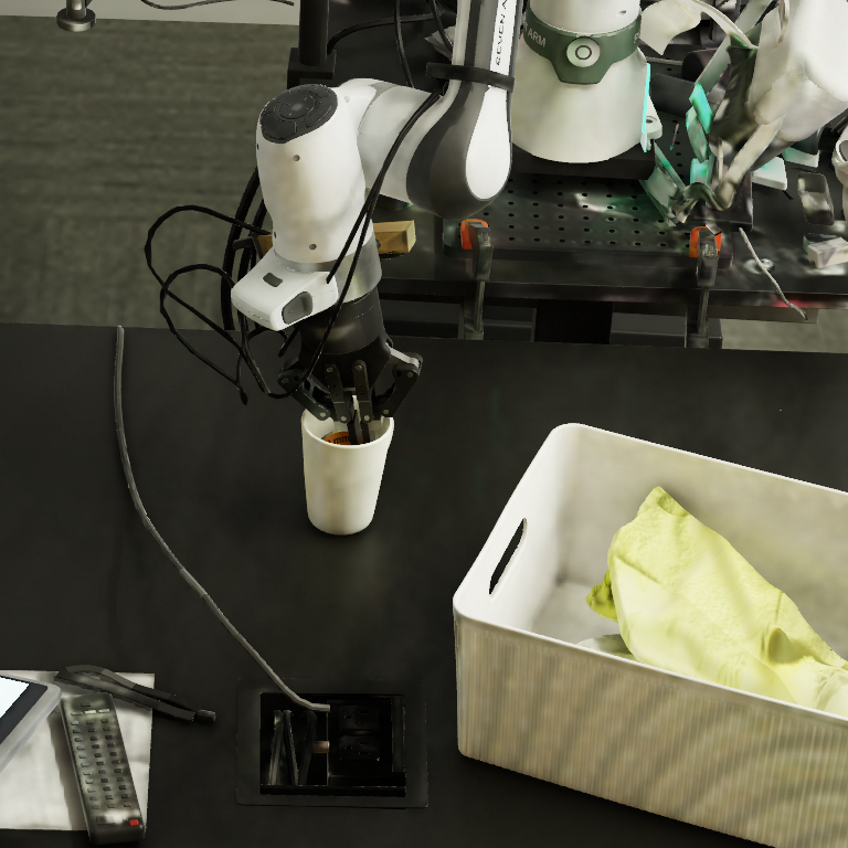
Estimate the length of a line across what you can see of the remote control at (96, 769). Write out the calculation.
Real span ≈ 4.6 cm
Endpoints: (75, 774), (128, 762)
Span in pixels = √((128 - 75)² + (774 - 762)²) = 54 px
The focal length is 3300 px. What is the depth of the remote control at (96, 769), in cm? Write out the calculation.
Depth = focal length · real span / span in pixels = 3300 · 4.6 / 54 = 281.1 cm
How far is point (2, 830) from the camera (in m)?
2.660
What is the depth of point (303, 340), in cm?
289.1
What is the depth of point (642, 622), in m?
2.779
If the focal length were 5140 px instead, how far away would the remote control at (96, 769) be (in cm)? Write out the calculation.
Depth = focal length · real span / span in pixels = 5140 · 4.6 / 54 = 437.9 cm
